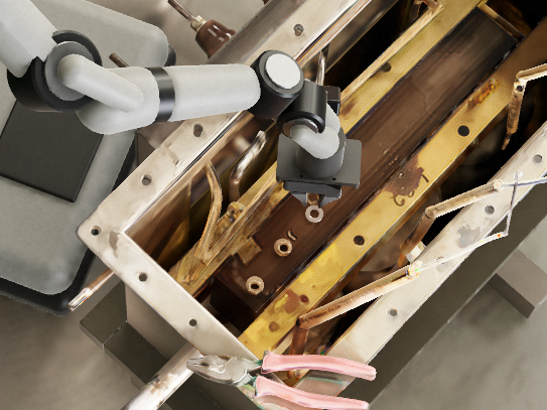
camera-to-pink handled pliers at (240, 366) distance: 2.4 meters
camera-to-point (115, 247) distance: 2.5 meters
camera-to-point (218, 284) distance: 2.6 meters
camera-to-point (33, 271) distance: 3.2 meters
